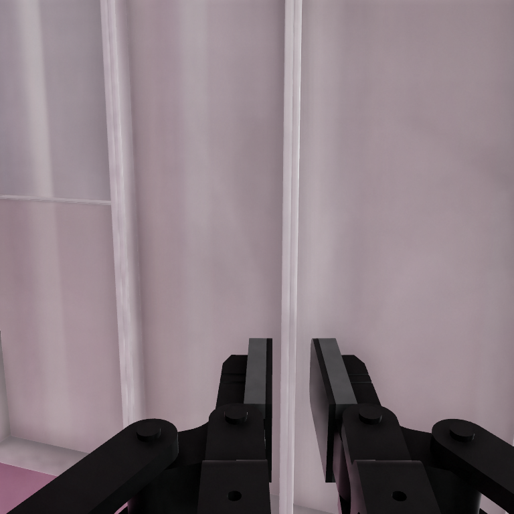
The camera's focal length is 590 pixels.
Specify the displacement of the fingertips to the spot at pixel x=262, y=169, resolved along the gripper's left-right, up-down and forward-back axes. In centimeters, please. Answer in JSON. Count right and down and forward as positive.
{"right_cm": -0.8, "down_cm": -5.4, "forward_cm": 3.4}

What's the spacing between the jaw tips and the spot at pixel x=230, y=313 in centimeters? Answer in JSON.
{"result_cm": 3.8}

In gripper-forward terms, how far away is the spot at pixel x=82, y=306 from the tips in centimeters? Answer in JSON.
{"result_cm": 5.3}

